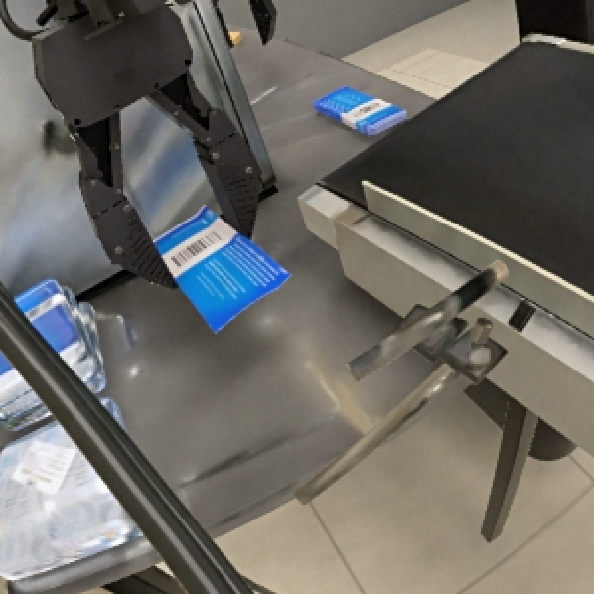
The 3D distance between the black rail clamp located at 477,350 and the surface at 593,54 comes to 36.0 cm.
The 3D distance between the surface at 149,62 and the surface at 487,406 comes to 86.2 cm.
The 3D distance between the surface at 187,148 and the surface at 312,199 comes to 16.3 cm.
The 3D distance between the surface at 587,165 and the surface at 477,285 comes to 14.5 cm.
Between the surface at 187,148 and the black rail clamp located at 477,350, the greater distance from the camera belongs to the surface at 187,148.
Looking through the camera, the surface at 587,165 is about 28.8 cm away.
